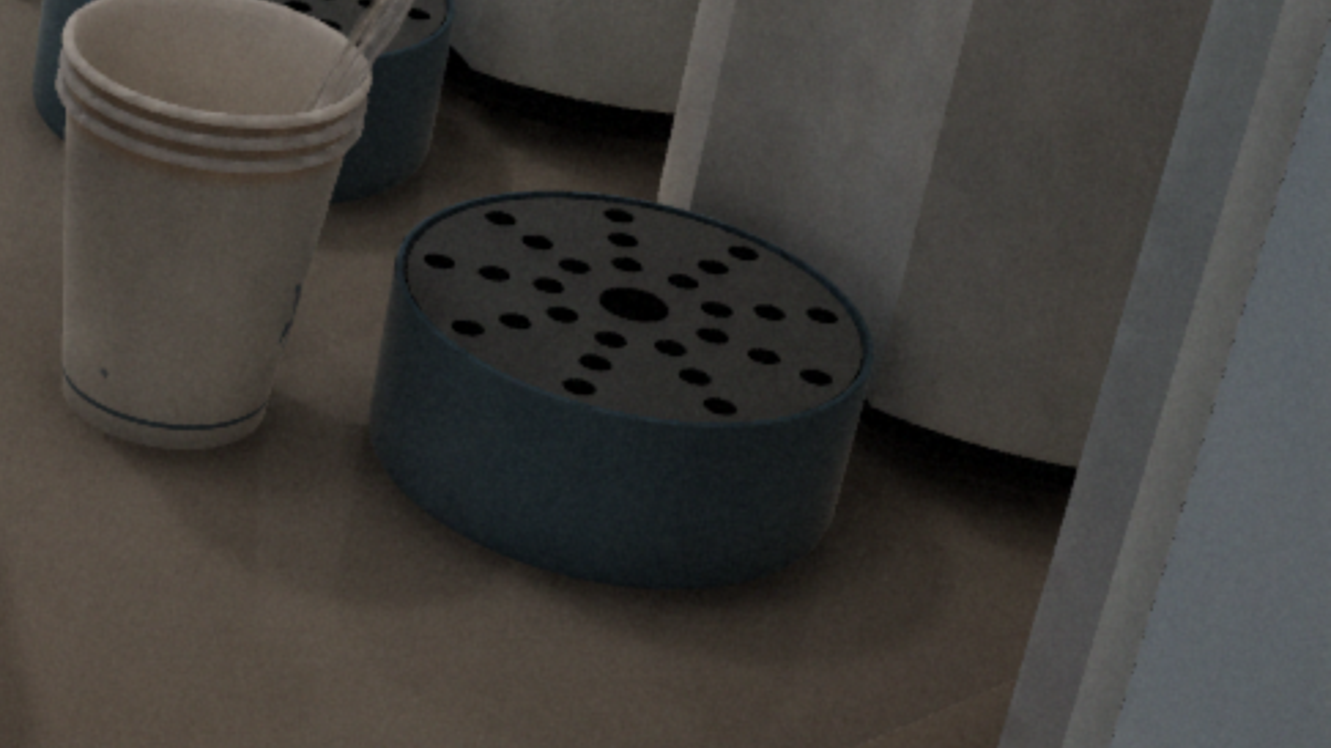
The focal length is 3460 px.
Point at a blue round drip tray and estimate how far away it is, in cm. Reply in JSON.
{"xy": [661, 354], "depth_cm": 81.3}
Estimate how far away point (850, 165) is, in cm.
86.8
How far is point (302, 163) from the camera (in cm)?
79.0
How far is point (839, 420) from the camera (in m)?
0.807
